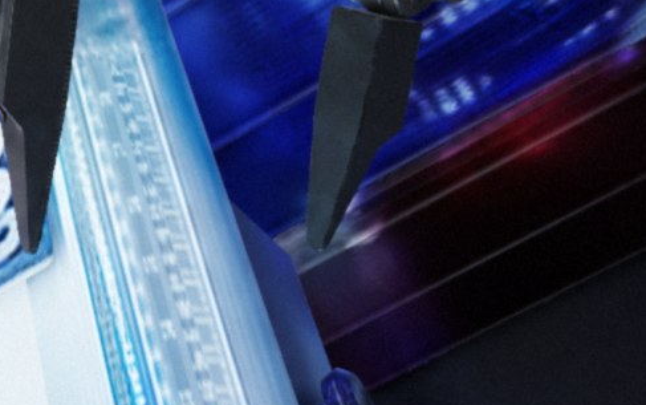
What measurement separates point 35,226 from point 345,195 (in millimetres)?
77

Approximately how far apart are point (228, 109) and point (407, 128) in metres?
0.145

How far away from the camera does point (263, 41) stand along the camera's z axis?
683 mm

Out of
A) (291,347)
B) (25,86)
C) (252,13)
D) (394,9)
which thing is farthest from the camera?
(252,13)

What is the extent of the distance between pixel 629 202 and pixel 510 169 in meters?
0.158

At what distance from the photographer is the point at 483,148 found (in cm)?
81.8

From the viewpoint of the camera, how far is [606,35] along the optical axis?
0.776 m

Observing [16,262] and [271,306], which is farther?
[271,306]

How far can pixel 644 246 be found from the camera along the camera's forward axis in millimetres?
1028

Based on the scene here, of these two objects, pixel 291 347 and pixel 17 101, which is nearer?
pixel 17 101

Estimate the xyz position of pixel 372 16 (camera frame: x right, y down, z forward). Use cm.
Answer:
(1.1, -4.3, 25.4)

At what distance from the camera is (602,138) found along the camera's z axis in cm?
87.4

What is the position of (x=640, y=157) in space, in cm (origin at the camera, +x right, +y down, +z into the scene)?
(26.3, -3.7, 91.3)

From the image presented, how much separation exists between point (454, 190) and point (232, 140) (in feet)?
0.675

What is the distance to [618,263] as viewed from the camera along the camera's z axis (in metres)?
1.032

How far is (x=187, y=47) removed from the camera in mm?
664

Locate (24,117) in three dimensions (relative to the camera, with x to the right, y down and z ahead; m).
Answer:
(-0.059, -0.017, 0.214)

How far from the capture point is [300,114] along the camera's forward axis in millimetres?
746

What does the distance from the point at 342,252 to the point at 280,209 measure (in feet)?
0.293

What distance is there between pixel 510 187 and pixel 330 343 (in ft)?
0.752

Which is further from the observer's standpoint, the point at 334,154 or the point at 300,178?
the point at 300,178

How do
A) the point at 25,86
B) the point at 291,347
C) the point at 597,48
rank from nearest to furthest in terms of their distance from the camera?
1. the point at 25,86
2. the point at 291,347
3. the point at 597,48

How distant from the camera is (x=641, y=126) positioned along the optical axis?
878 millimetres
